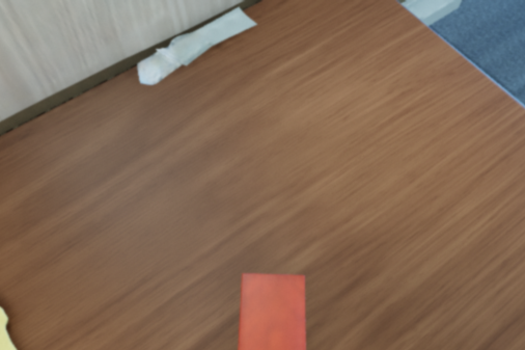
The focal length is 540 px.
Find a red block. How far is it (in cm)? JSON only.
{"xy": [284, 333], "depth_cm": 22.9}
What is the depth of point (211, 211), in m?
0.33
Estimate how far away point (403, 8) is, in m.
0.42
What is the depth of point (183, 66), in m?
0.38
